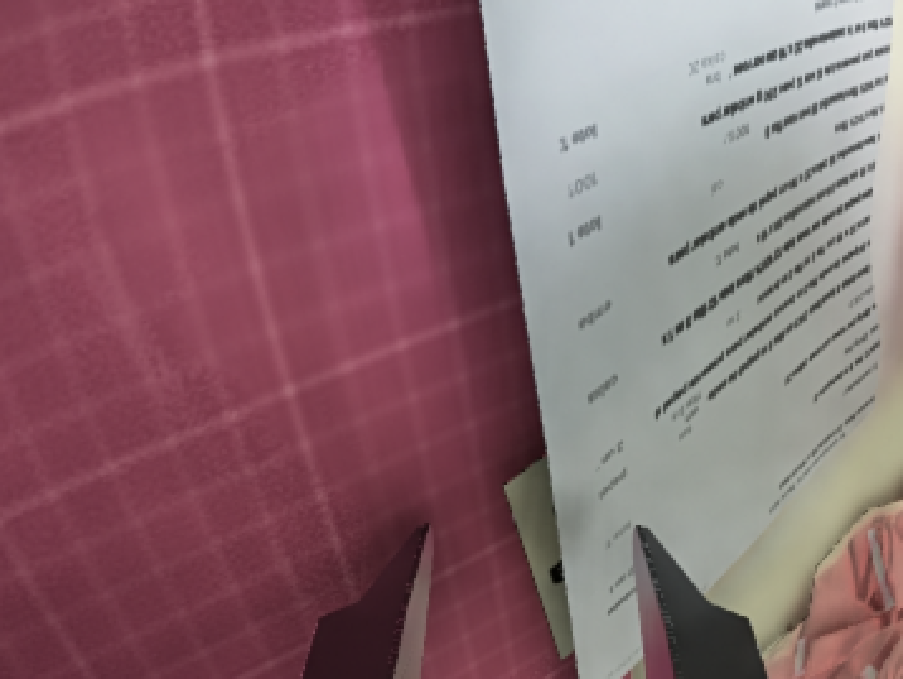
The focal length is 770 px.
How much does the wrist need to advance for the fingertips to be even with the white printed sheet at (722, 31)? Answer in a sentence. In the gripper's forward direction, the gap from the tips to the white printed sheet at (722, 31) measures 0.028 metres.
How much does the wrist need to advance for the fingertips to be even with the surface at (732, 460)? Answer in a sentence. In the gripper's forward direction, the gap from the tips to the surface at (732, 460) measures 0.046 metres.
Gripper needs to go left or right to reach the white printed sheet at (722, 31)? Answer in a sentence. To center on the white printed sheet at (722, 31), the arm must translate right.
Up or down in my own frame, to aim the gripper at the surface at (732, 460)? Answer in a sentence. To aim directly at the surface at (732, 460), the end effector must shift, in its own frame, down.
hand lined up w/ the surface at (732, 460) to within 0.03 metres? No.
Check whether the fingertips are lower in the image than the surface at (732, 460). Yes.
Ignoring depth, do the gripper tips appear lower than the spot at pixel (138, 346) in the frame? Yes.
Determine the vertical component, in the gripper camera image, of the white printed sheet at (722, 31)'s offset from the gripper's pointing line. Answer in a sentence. The TCP, moving up or down in the tool frame to center on the white printed sheet at (722, 31), needs to go 0.090 metres up.
